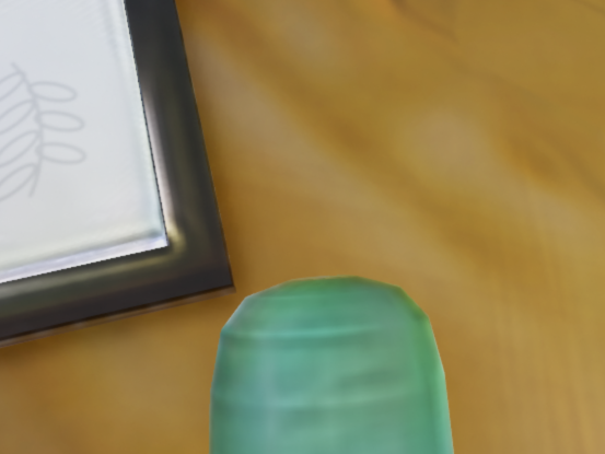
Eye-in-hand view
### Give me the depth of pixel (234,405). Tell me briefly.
About 8.2 cm from the camera.

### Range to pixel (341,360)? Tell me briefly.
7.9 cm or so.

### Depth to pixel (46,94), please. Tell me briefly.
I'd say 19.2 cm.

